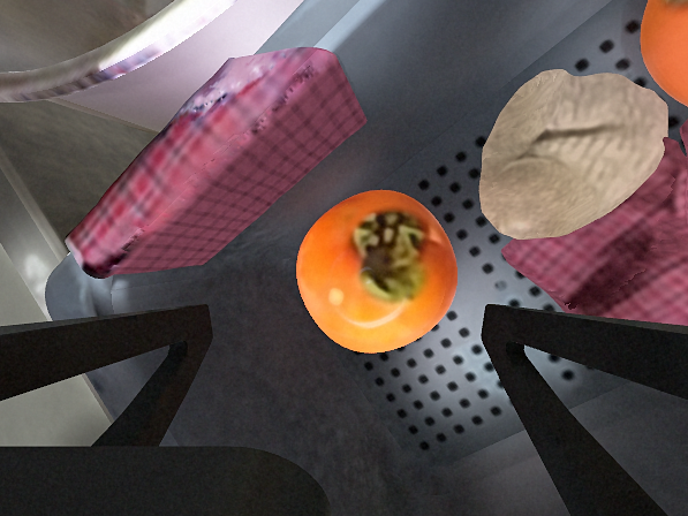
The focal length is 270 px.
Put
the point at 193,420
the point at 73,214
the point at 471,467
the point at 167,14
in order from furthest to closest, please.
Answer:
the point at 471,467 > the point at 73,214 > the point at 193,420 > the point at 167,14

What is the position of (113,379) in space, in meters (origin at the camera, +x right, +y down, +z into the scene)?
(-0.090, 0.047, 0.106)

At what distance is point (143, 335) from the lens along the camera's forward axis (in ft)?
0.218

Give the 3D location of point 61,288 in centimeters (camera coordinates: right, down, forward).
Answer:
(-11.3, 1.2, 10.8)

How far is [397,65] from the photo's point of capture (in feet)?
0.312

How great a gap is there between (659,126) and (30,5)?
0.353 m

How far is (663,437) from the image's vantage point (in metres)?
0.122

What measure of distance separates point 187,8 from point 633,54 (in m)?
0.195

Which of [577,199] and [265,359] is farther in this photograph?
[265,359]

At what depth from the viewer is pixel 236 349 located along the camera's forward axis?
0.138m

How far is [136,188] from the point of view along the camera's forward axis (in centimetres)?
9.1

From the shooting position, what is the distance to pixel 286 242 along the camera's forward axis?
17.5cm

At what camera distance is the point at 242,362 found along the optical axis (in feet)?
0.447

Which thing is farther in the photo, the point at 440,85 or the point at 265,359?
the point at 265,359

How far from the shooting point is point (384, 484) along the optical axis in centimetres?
15.9

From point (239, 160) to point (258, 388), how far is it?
0.353 feet

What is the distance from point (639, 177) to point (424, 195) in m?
0.096

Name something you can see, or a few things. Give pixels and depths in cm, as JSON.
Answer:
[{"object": "orange persimmon", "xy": [392, 288], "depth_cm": 11.6}, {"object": "pink checked rag", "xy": [203, 151], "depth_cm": 8.4}]
